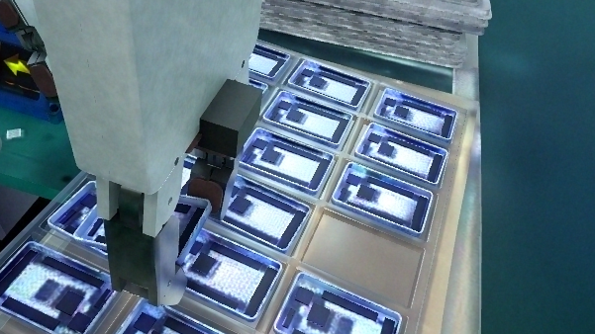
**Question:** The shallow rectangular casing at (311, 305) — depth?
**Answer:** 442 millimeters

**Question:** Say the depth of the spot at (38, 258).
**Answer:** 430 millimeters

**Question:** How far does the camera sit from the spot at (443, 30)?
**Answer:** 726 millimeters

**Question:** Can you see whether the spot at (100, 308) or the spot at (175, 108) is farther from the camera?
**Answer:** the spot at (100, 308)

